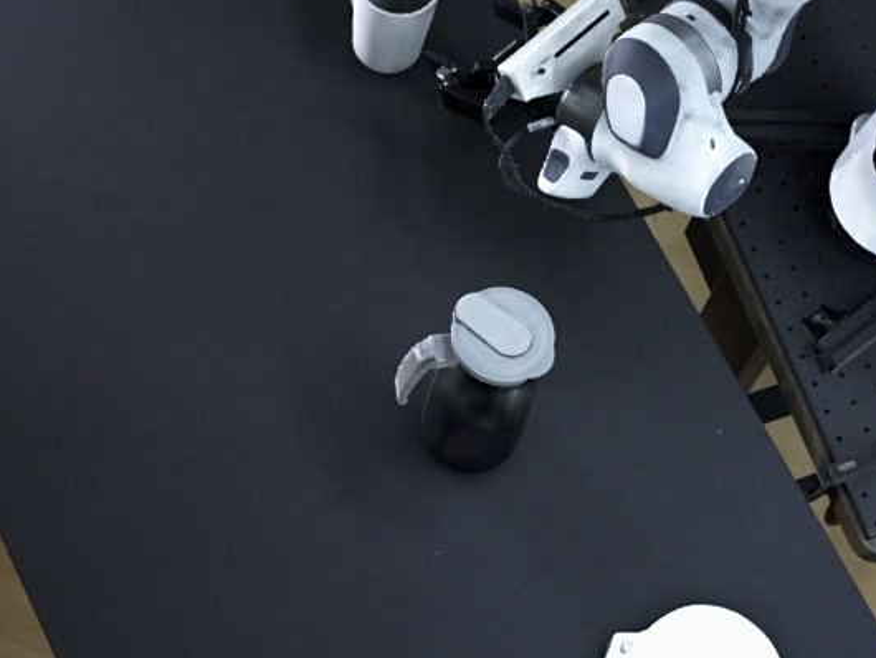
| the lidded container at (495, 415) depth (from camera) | 1.9 m |
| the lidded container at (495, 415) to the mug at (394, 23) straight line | 0.4 m |
